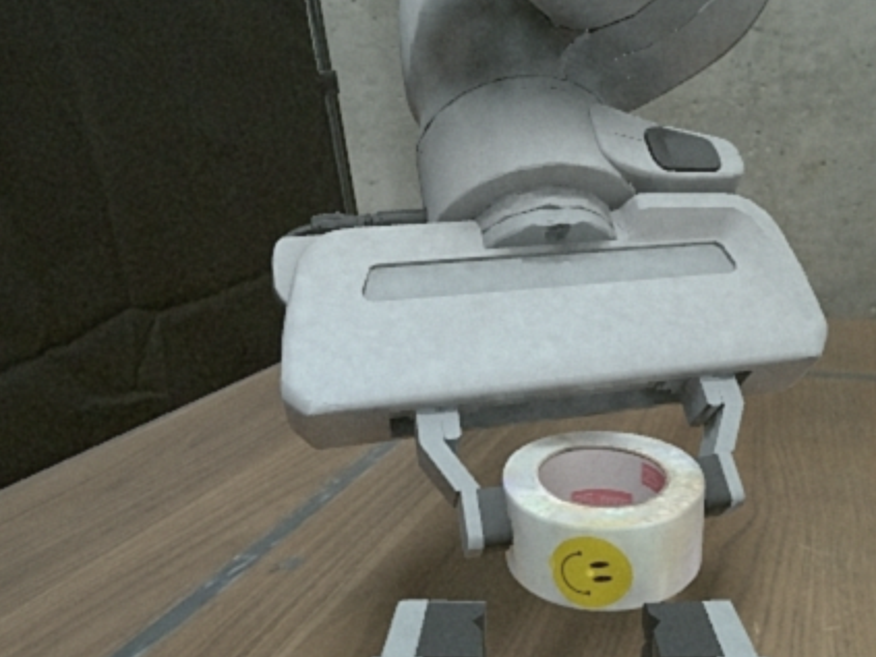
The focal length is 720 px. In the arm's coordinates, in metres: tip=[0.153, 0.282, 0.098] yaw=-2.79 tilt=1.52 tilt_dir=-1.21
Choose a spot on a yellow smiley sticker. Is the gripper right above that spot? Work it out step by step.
Yellow smiley sticker: at (585, 585)
Where the gripper would land: below the image
Offset right in the image ≈ 0.008 m
Offset up in the image ≈ 0.077 m
Image right, in the arm's axes = (cos(yaw), sin(yaw)) = (cos(-2.79), sin(-2.79)) = (-0.939, -0.344)
Image up, in the arm's axes = (-sin(yaw), cos(yaw)) = (0.344, -0.939)
Move = offset right * image right + offset up * image up = 0.008 * (-0.939, -0.344) + 0.077 * (0.344, -0.939) = (0.019, -0.075) m
Goal = tip + move = (0.153, 0.282) + (0.019, -0.075) = (0.172, 0.207) m
Length of the move = sqrt(0.019^2 + (-0.075)^2) = 0.077 m
Lined up (within 0.02 m)? 0.077 >= 0.02, so no
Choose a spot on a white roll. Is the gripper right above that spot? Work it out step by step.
White roll: at (618, 475)
Where the gripper would land: below the image
Offset right in the image ≈ 0.024 m
Offset up in the image ≈ 0.129 m
Image right, in the arm's axes = (cos(yaw), sin(yaw)) = (cos(-2.79), sin(-2.79)) = (-0.939, -0.344)
Image up, in the arm's axes = (-sin(yaw), cos(yaw)) = (0.344, -0.939)
Move = offset right * image right + offset up * image up = 0.024 * (-0.939, -0.344) + 0.129 * (0.344, -0.939) = (0.022, -0.129) m
Goal = tip + move = (0.153, 0.282) + (0.022, -0.129) = (0.175, 0.153) m
Length of the move = sqrt(0.022^2 + (-0.129)^2) = 0.131 m
Lined up (within 0.02 m)? 0.131 >= 0.02, so no
